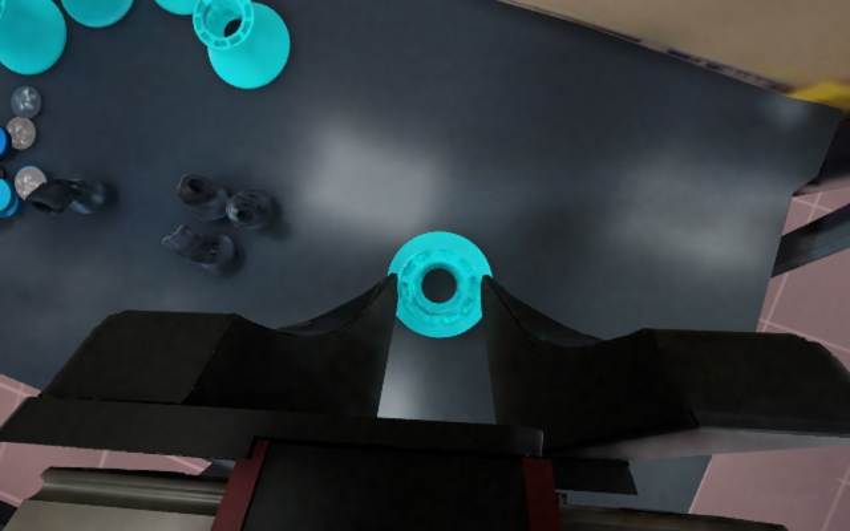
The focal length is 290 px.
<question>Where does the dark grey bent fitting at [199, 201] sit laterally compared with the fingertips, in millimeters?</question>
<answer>157 millimeters left</answer>
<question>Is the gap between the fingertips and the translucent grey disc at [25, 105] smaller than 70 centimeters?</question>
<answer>Yes</answer>
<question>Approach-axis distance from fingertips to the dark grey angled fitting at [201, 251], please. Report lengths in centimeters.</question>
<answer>2.7 centimeters</answer>
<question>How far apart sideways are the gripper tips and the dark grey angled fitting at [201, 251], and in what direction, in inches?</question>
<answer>6.2 inches left</answer>
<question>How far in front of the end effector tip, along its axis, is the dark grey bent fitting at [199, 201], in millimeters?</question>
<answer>51 millimeters</answer>
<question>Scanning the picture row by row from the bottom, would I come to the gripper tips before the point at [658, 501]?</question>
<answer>No</answer>
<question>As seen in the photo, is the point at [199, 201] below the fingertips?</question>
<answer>No</answer>
